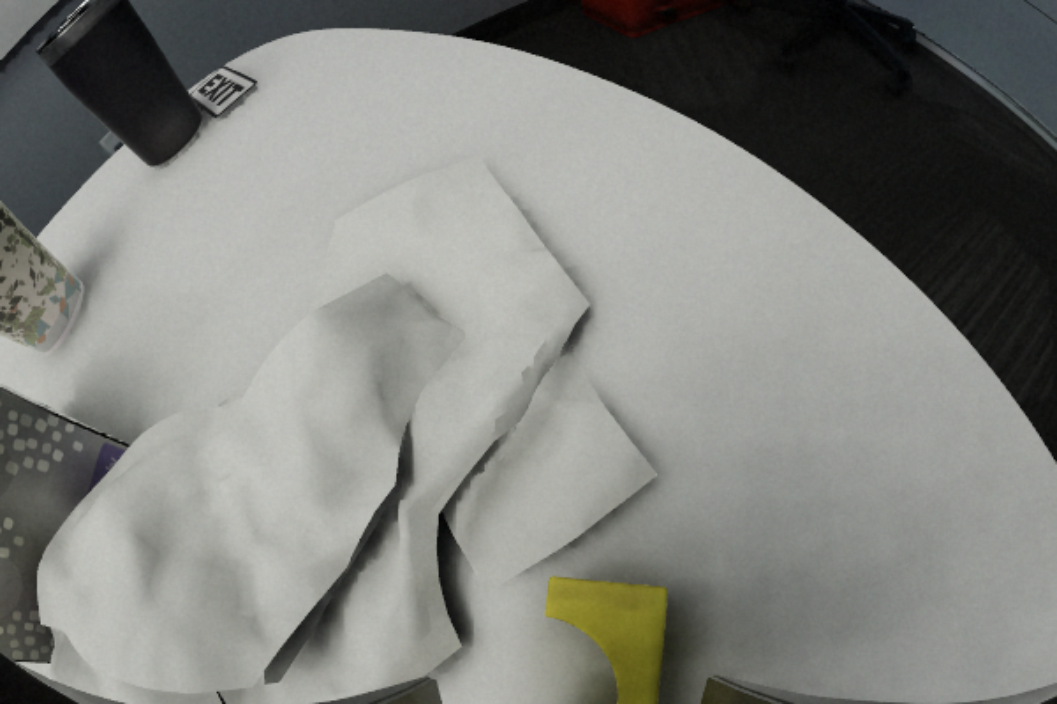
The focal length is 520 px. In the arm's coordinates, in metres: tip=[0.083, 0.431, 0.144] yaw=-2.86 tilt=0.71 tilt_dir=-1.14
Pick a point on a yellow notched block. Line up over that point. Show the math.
Yellow notched block: at (638, 632)
Where the gripper would land: (588, 665)
Offset right in the picture ≈ 0.015 m
Offset up in the picture ≈ 0.013 m
Picture right, in the arm's axes = (cos(yaw), sin(yaw)) = (cos(-2.86), sin(-2.86)) = (-0.961, -0.278)
Picture up, in the arm's axes = (-sin(yaw), cos(yaw)) = (0.278, -0.961)
Move = offset right * picture right + offset up * picture up = 0.015 * (-0.961, -0.278) + 0.013 * (0.278, -0.961) = (-0.011, -0.017) m
New position = tip + move = (0.083, 0.431) + (-0.011, -0.017) = (0.072, 0.414) m
Length of the move = sqrt((-0.011)^2 + (-0.017)^2) = 0.02025 m
Lined up already (within 0.02 m)? 0.02025 >= 0.02, so no
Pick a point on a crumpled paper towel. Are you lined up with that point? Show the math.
Crumpled paper towel: at (159, 602)
Where the gripper would land: (588, 665)
Offset right in the picture ≈ -0.117 m
Offset up in the picture ≈ 0.008 m
Picture right, in the arm's axes = (cos(yaw), sin(yaw)) = (cos(-2.86), sin(-2.86)) = (-0.961, -0.278)
Picture up, in the arm's axes = (-sin(yaw), cos(yaw)) = (0.278, -0.961)
Move = offset right * picture right + offset up * picture up = -0.117 * (-0.961, -0.278) + 0.008 * (0.278, -0.961) = (0.115, 0.025) m
New position = tip + move = (0.083, 0.431) + (0.115, 0.025) = (0.198, 0.456) m
Length of the move = sqrt(0.115^2 + 0.025^2) = 0.118 m
Lined up (within 0.02 m)? 0.118 >= 0.02, so no
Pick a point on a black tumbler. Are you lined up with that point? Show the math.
Black tumbler: at (97, 55)
Where the gripper would land: (588, 665)
Offset right in the picture ≈ -0.291 m
Offset up in the picture ≈ 0.288 m
Picture right, in the arm's axes = (cos(yaw), sin(yaw)) = (cos(-2.86), sin(-2.86)) = (-0.961, -0.278)
Picture up, in the arm's axes = (-sin(yaw), cos(yaw)) = (0.278, -0.961)
Move = offset right * picture right + offset up * picture up = -0.291 * (-0.961, -0.278) + 0.288 * (0.278, -0.961) = (0.360, -0.196) m
New position = tip + move = (0.083, 0.431) + (0.360, -0.196) = (0.443, 0.235) m
Length of the move = sqrt(0.360^2 + (-0.196)^2) = 0.410 m
Lined up (within 0.02 m)? 0.410 >= 0.02, so no
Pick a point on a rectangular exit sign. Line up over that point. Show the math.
Rectangular exit sign: at (228, 94)
Where the gripper would land: (588, 665)
Offset right in the picture ≈ -0.270 m
Offset up in the picture ≈ 0.348 m
Picture right, in the arm's axes = (cos(yaw), sin(yaw)) = (cos(-2.86), sin(-2.86)) = (-0.961, -0.278)
Picture up, in the arm's axes = (-sin(yaw), cos(yaw)) = (0.278, -0.961)
Move = offset right * picture right + offset up * picture up = -0.270 * (-0.961, -0.278) + 0.348 * (0.278, -0.961) = (0.356, -0.259) m
New position = tip + move = (0.083, 0.431) + (0.356, -0.259) = (0.439, 0.172) m
Length of the move = sqrt(0.356^2 + (-0.259)^2) = 0.440 m
Lined up already (within 0.02 m)? 0.440 >= 0.02, so no
